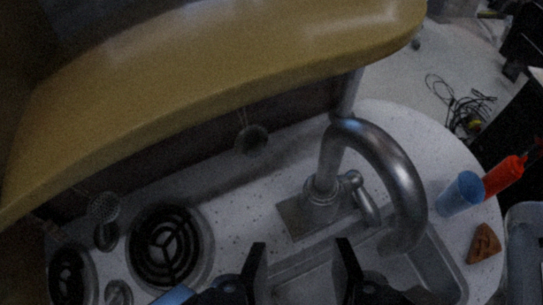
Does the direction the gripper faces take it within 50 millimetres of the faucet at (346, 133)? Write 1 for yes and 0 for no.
0
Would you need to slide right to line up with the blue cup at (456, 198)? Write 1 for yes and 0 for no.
1
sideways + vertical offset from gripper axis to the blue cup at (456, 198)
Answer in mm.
189 right; 15 down
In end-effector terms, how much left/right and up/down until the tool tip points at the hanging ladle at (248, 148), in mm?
56 left; 41 up
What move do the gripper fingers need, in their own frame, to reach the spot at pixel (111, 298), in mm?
237 left; 134 down; 53 forward
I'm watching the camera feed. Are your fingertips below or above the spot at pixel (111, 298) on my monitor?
above
